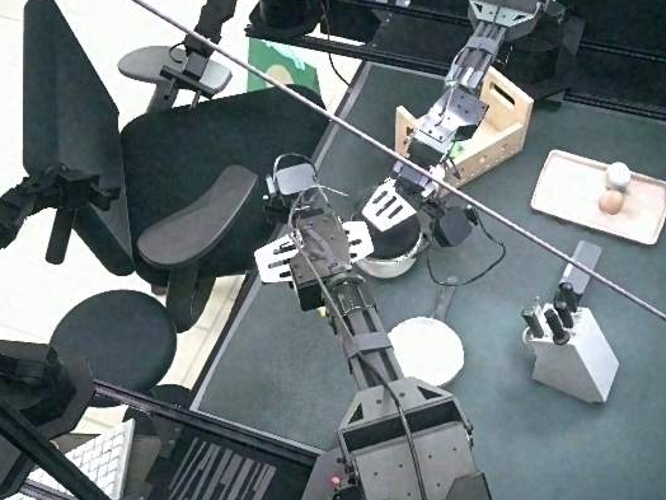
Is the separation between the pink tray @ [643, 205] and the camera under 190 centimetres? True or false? true
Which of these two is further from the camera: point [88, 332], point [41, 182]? point [88, 332]
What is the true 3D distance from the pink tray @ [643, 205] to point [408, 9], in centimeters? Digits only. 67.9
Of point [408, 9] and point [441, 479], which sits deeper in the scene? point [408, 9]
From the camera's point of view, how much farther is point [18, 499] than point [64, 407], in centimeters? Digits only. 19.4
